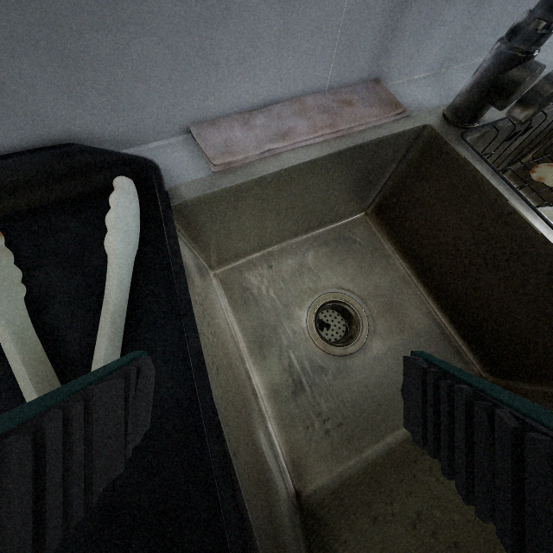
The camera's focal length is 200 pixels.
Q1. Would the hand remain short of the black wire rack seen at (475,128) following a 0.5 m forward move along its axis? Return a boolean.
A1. false

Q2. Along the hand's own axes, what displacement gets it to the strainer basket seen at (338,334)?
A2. 0.121 m to the right; 0.078 m down; 0.324 m forward

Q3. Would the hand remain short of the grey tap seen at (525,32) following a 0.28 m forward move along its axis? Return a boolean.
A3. false

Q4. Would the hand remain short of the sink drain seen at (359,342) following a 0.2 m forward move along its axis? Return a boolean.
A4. true

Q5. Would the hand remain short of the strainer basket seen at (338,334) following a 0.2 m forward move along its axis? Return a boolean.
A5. true

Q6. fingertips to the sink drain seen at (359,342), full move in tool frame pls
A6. 0.142 m to the right; 0.077 m down; 0.276 m forward

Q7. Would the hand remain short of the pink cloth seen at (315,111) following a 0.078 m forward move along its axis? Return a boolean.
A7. true

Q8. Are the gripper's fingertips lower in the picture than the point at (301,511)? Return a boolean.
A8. false

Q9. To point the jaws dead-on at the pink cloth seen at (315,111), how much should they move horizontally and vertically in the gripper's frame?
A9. 0.050 m to the right; 0.249 m up

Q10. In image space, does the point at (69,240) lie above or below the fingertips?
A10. above

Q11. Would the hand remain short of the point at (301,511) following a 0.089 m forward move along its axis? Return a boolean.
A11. true

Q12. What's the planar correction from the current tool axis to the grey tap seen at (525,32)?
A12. 0.243 m to the right; 0.275 m up

